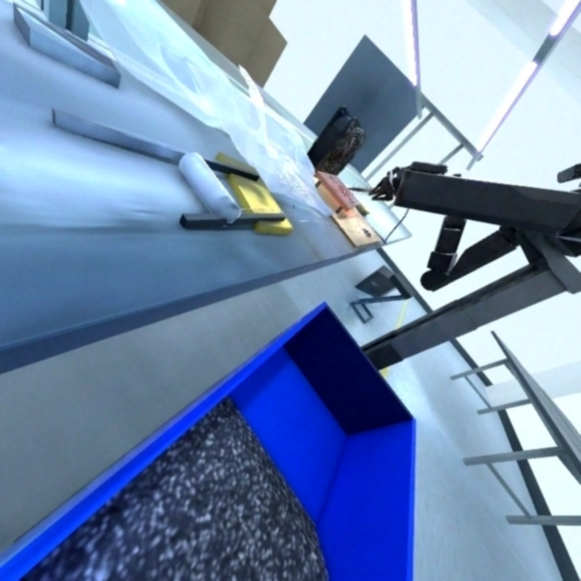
How far away does the red perforated board at (332, 182) sit from the point where this was shot? (in millimetres) Number only.
729
am i right that the blue bin at (290, 407) is further from camera than the clear plastic bag at (276, 140)
Yes or no?
Yes
the camera and the black fan at (339, 150) more than 1000 mm apart? Yes or no?
No
As seen in the photo, which lies farther from the camera: the elongated metallic block at (64, 42) or the point at (132, 325)?
elongated metallic block at (64, 42)
